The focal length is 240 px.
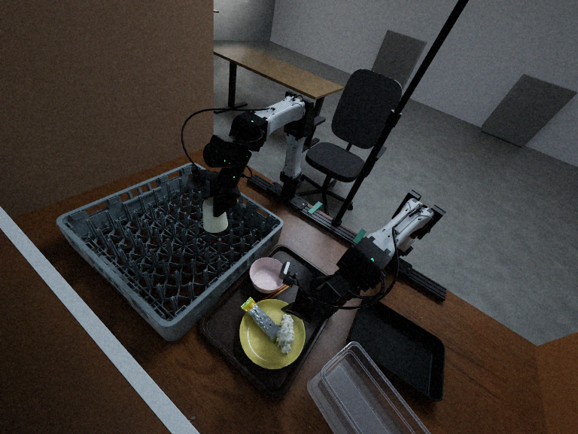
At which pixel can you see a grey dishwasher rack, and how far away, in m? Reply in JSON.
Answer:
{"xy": [72, 222], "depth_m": 0.716}

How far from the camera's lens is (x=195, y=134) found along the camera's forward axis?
46.44 inches

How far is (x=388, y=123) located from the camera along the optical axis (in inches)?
28.64

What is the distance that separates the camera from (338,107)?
6.784 feet

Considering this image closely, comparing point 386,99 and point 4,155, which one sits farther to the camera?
point 386,99

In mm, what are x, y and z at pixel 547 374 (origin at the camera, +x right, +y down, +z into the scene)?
(825, 501, 756)

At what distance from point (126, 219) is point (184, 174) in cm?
27.4

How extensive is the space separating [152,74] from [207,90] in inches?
10.51

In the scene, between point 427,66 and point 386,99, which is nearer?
point 427,66

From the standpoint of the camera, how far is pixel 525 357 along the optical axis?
81.5 cm

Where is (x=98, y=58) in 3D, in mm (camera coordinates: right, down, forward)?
(-580, -484, 723)

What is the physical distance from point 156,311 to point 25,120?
65.8 cm

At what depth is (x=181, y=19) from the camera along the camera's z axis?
85.1cm

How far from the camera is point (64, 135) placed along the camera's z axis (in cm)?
75.5

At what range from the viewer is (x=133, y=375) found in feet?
0.86

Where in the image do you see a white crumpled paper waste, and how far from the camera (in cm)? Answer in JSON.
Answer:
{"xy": [284, 335], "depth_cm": 65.8}

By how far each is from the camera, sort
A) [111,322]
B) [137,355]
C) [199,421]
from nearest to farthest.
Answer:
[199,421], [137,355], [111,322]

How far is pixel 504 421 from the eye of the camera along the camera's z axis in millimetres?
660

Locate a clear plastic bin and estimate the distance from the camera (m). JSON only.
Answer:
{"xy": [345, 386], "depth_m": 0.630}

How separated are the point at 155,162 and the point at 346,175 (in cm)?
135.1
